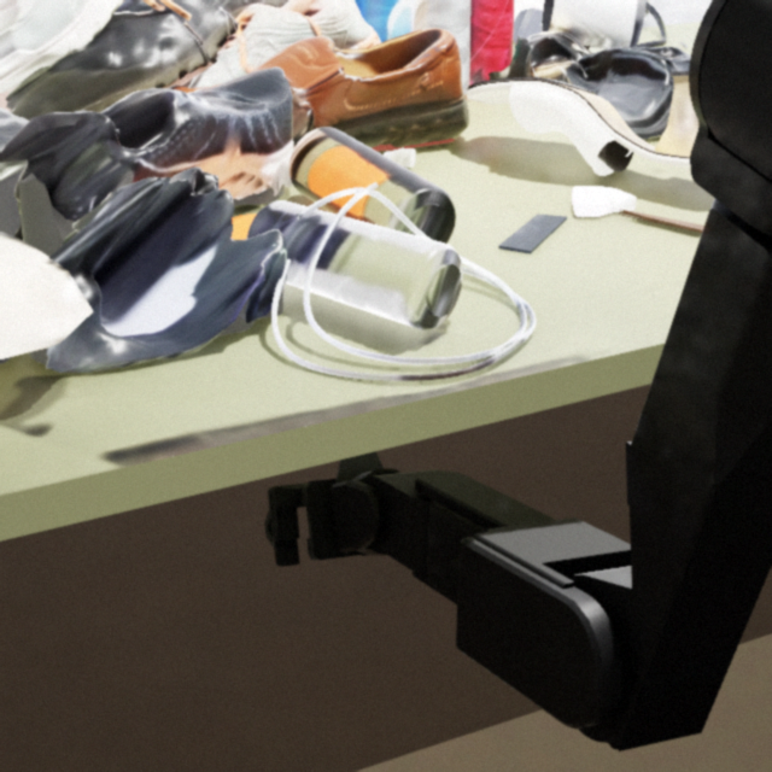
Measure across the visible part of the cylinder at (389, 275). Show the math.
Actual size: about 6.0 cm
Opposite edges: (376, 314), (404, 232)
Size in pixels = sqrt((404 - 376)^2 + (314 - 232)^2) = 87 px
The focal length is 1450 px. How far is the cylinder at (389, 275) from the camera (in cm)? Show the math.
Depth = focal length * actual size / size in pixels = 1450 * 6.0 / 87 = 100.0 cm
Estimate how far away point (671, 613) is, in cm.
79.8
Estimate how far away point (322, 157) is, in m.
1.17
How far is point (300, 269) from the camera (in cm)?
103.0
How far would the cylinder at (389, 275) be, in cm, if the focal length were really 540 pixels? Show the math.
Depth = focal length * actual size / size in pixels = 540 * 6.0 / 87 = 37.2 cm
